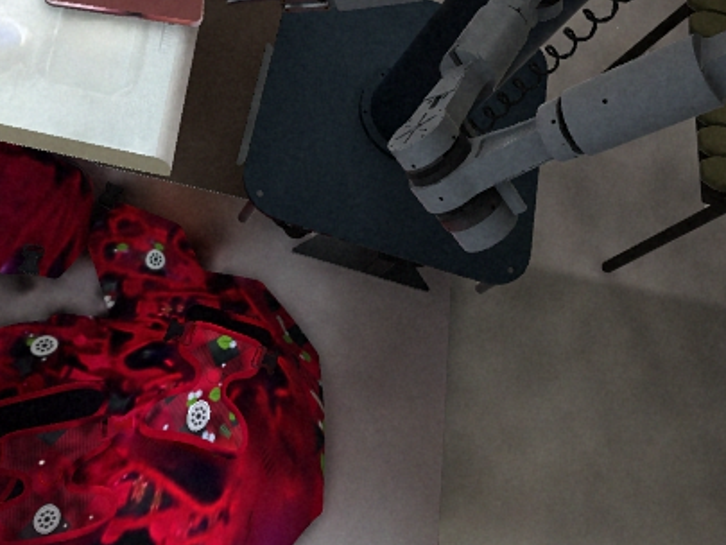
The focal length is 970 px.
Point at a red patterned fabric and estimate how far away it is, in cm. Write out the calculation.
Location: (56, 434)
Endpoints: (50, 387), (50, 543)
Span in the image = 543 − 387 = 156 px
True span ≈ 23.2 cm
Depth = focal length × true span / span in the image = 970 × 23.2 / 156 = 144.3 cm
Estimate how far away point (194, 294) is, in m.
1.726
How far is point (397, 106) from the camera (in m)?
1.618
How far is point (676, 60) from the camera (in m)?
0.728
